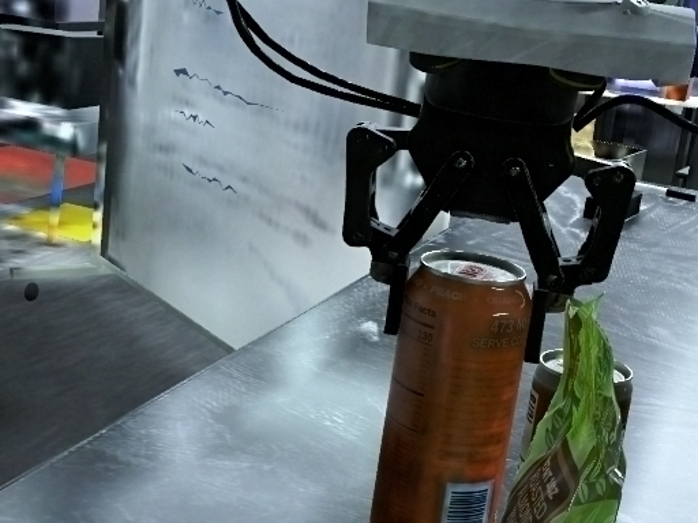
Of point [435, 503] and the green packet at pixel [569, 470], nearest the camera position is the green packet at pixel [569, 470].
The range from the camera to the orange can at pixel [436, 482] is 61.2 cm.
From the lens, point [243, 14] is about 56.7 cm away.
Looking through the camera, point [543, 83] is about 55.9 cm away.
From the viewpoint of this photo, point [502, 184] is 59.6 cm away.
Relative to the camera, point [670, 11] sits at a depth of 50.1 cm.
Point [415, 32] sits 49.8 cm from the camera.
